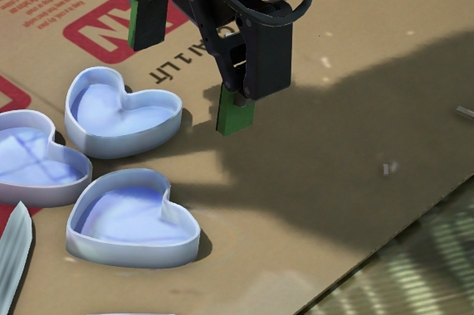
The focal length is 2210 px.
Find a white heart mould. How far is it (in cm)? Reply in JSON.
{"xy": [149, 123], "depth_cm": 150.7}
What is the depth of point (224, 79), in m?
1.334
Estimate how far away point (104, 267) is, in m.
1.402
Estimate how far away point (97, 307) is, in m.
1.374
